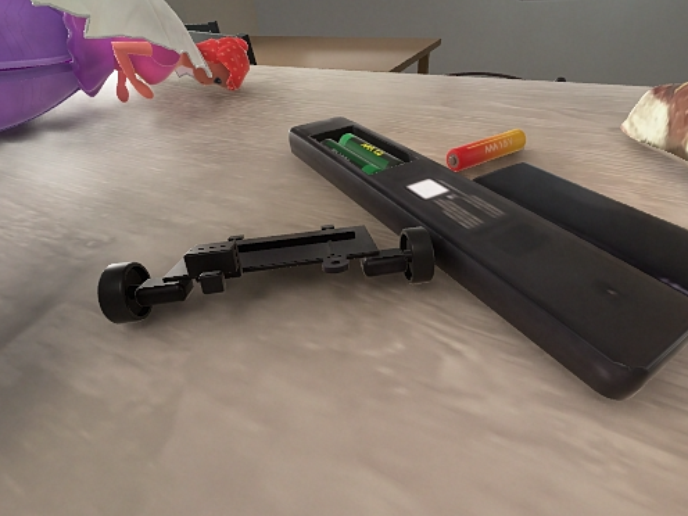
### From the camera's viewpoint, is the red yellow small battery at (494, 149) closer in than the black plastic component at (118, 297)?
No

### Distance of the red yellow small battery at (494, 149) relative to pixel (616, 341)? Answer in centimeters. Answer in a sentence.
The 3D distance between pixel (616, 341) and the red yellow small battery at (494, 149) comes to 11.3 cm.

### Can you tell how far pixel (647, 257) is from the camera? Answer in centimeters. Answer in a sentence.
From the look of it, pixel (647, 257) is 9.7 cm from the camera.

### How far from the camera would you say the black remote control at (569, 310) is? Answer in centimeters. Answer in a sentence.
Measured from the camera, the black remote control at (569, 310) is 7.7 cm away.

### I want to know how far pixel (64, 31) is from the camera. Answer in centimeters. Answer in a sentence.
In camera coordinates, pixel (64, 31) has a depth of 22.3 cm.

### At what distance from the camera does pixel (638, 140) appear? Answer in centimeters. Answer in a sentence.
From the look of it, pixel (638, 140) is 16.7 cm from the camera.

